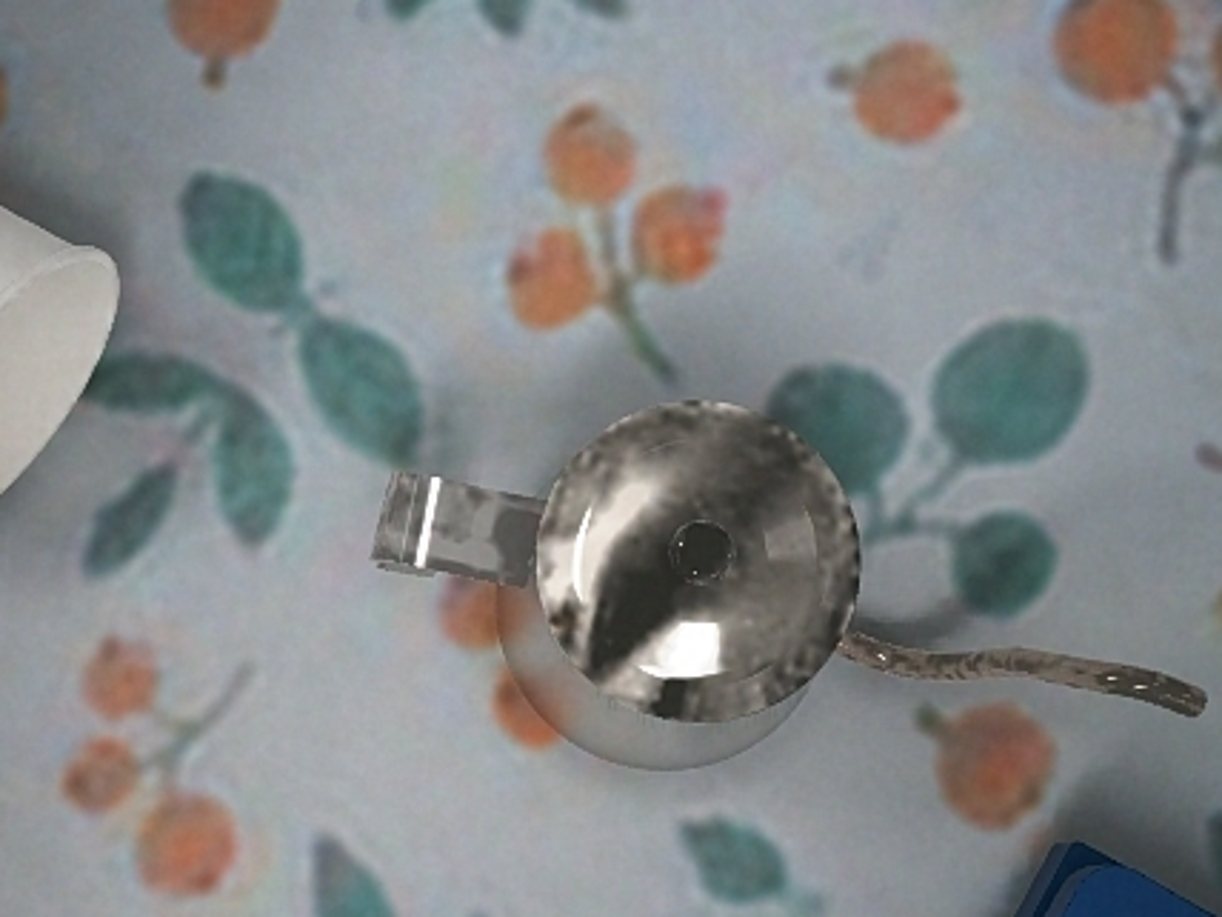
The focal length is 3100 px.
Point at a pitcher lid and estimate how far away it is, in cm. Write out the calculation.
Location: (698, 527)
Opposite edges: (582, 446), (813, 676)
Span in pixels = sqrt((813 - 582)^2 + (676 - 446)^2) = 326 px
Physical span ≈ 6.5 cm
Depth = focal length * physical span / span in pixels = 3100 * 6.5 / 326 = 61.8 cm
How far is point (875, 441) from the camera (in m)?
0.696
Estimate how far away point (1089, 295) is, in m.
0.699
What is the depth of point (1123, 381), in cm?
69.6
